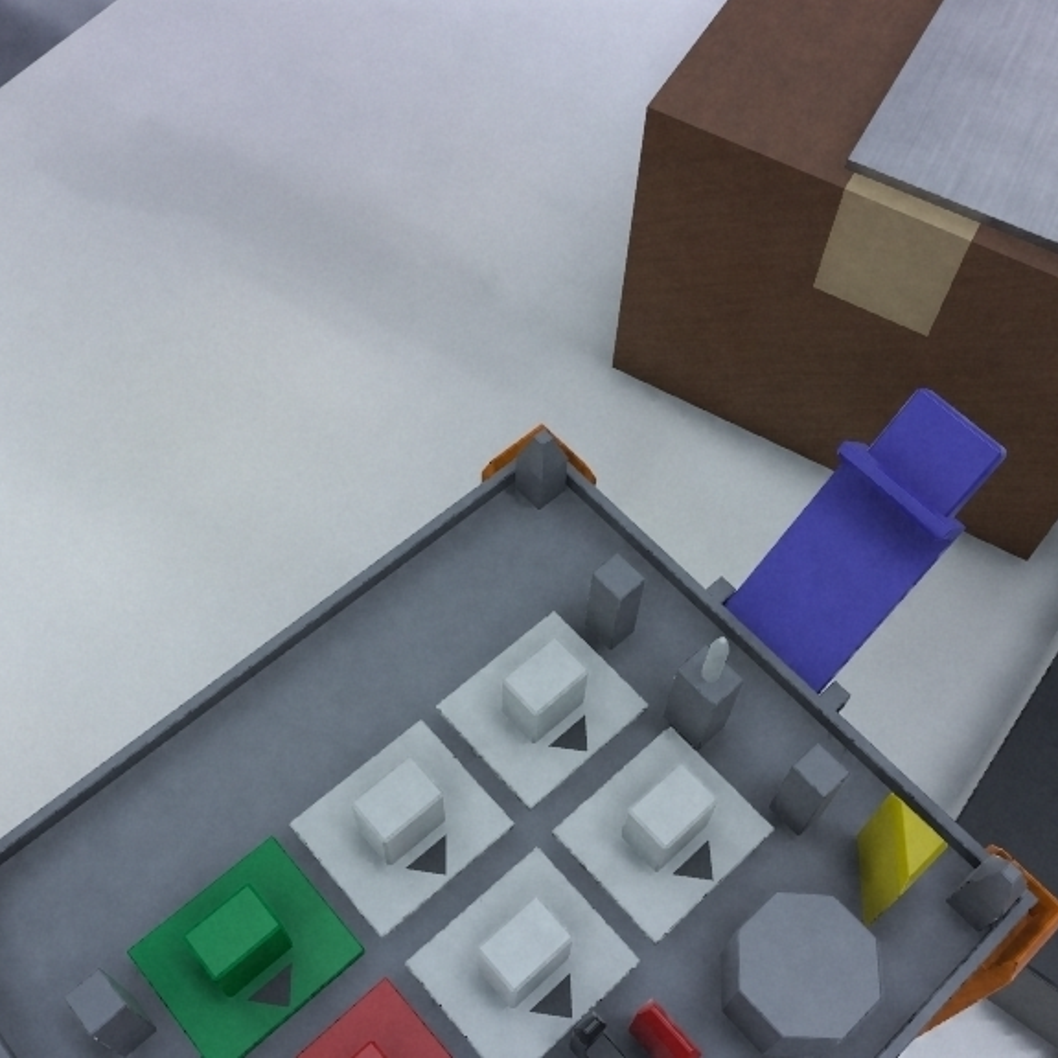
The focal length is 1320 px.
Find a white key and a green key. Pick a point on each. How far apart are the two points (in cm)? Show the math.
White key: pixel (654, 821), depth ≈ 23.4 cm
Green key: pixel (262, 913), depth ≈ 22.4 cm
Offset across the image ≈ 6.9 cm
Depth offset = 23.4 - 22.4 = 1.0 cm
Total distance = √(offset across the image² + depth offset²) = √(6.9² + 1.0²) = 7.0 cm
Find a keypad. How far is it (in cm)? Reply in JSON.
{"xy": [797, 955], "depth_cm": 22.2}
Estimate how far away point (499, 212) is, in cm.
50.7
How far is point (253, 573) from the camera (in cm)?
42.5
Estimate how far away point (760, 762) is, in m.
0.259
